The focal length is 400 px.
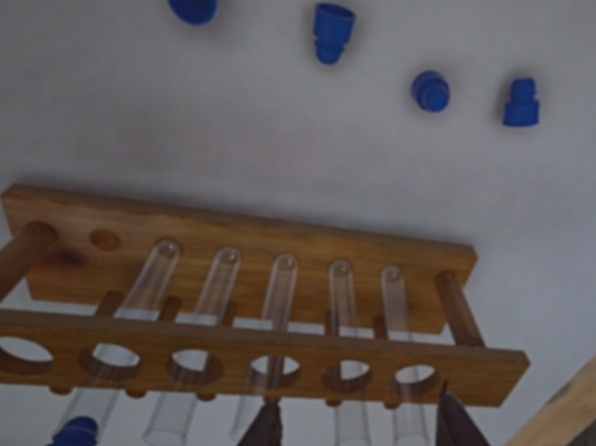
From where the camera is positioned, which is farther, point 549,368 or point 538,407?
point 538,407

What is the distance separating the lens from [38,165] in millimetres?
210

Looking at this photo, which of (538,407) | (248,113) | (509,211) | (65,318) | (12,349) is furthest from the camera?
(538,407)

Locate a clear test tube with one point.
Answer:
[181, 403]

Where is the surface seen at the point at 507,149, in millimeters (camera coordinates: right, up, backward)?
(107, 38, -188)

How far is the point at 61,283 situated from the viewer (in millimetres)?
235

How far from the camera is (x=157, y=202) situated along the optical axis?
0.708 feet

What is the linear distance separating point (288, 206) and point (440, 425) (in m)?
0.144

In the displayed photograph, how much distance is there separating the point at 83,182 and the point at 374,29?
155 millimetres

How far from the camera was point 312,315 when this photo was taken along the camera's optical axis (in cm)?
24.3

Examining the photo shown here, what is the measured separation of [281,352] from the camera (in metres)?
0.154

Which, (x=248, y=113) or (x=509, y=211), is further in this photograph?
(x=509, y=211)

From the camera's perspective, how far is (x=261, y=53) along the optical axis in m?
0.173

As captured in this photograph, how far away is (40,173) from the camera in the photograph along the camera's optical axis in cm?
21.2

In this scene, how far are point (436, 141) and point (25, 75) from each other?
18.0 centimetres

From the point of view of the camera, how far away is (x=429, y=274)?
0.724 feet

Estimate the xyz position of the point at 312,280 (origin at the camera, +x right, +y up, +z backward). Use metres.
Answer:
(0.010, -0.033, -0.227)
